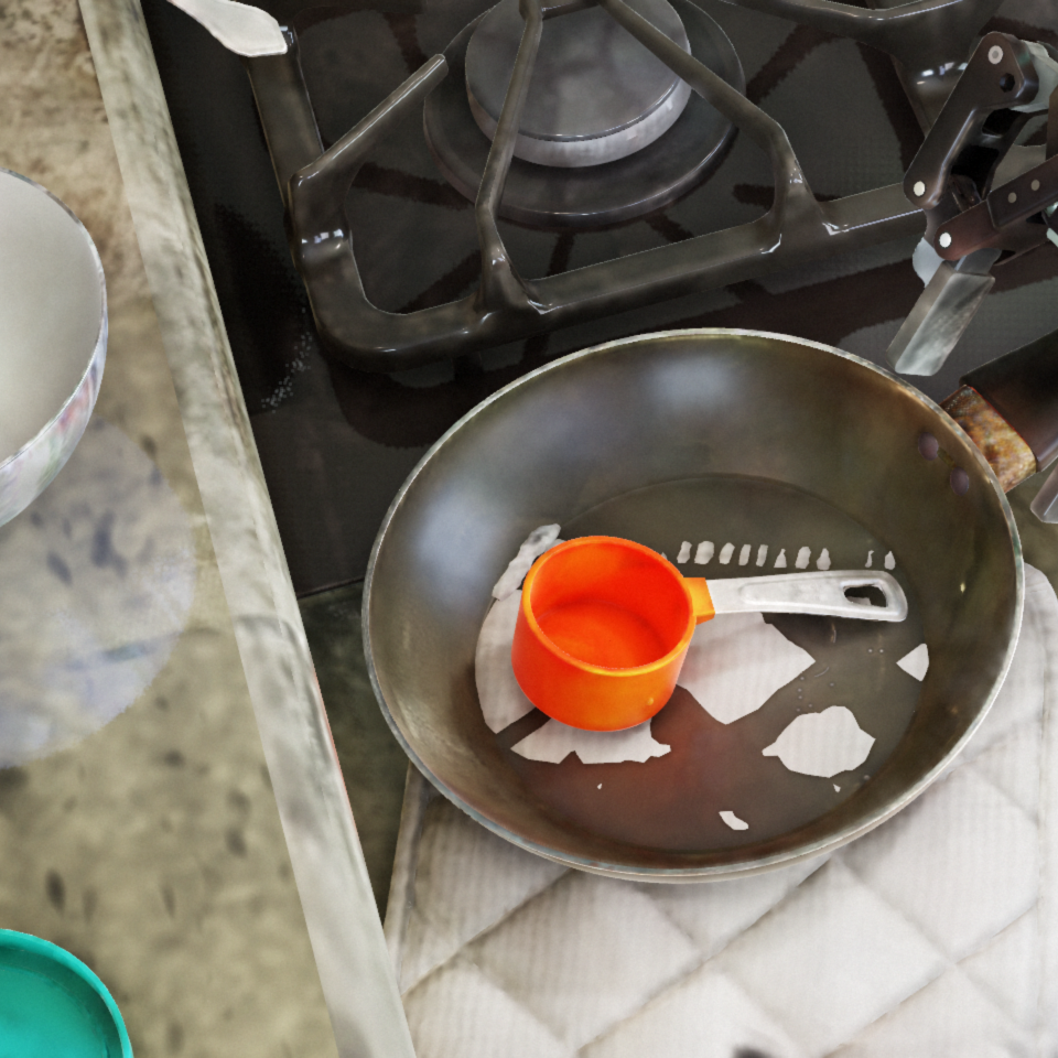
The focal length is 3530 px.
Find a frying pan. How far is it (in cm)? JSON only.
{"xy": [812, 416], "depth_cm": 112.7}
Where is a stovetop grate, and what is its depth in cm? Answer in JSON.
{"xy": [359, 326], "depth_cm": 116.9}
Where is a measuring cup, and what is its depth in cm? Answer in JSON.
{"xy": [617, 606], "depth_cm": 110.7}
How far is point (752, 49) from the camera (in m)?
1.256
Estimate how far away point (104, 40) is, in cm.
106.9
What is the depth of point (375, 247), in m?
1.224
